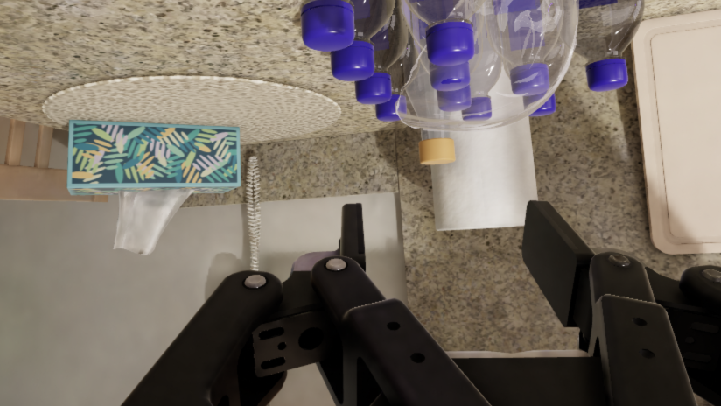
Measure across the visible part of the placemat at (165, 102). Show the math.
True size ≈ 36.2 cm
Edges: (54, 93), (338, 118)
Size in the image = sqrt((338 - 54)^2 + (118 - 93)^2) = 285 px
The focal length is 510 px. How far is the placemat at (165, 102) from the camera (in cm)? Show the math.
Depth = focal length * true size / size in the image = 510 * 36.2 / 285 = 64.8 cm
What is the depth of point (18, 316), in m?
1.071
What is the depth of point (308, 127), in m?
0.809
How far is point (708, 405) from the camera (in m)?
0.717
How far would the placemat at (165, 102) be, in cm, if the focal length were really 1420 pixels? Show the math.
Depth = focal length * true size / size in the image = 1420 * 36.2 / 285 = 180.4 cm
